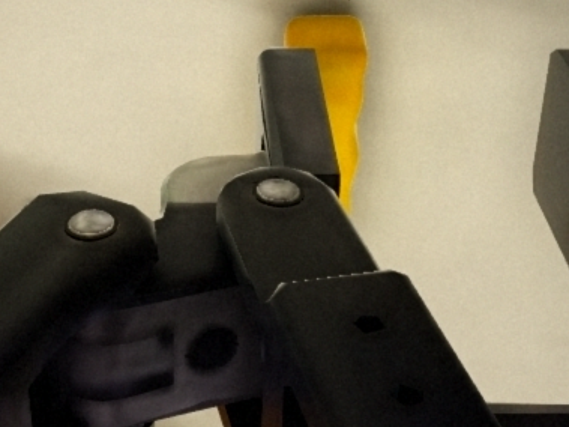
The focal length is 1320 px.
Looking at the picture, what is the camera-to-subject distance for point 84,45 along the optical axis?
196 mm

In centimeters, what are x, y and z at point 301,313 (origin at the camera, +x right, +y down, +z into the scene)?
(0.1, 0.8, 10.5)

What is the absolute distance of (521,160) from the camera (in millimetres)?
218

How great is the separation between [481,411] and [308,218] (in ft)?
0.119

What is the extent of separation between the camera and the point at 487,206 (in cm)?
22.5

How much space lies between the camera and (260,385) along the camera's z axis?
0.134 meters

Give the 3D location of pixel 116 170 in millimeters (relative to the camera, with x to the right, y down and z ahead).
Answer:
(-27, -7, 214)

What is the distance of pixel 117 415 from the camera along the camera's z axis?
129mm

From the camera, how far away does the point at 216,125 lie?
209 mm

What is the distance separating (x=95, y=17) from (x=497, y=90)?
64 mm

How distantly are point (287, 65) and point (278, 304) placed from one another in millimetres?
61

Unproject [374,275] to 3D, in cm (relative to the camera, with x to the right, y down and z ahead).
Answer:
(0.7, 0.5, 10.9)

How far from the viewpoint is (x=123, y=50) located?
197 mm

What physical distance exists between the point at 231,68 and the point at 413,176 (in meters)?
0.038

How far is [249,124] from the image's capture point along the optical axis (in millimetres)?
209

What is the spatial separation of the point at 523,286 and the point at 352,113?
6.4 cm

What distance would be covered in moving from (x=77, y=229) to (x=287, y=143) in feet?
0.104

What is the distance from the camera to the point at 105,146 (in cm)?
21.0
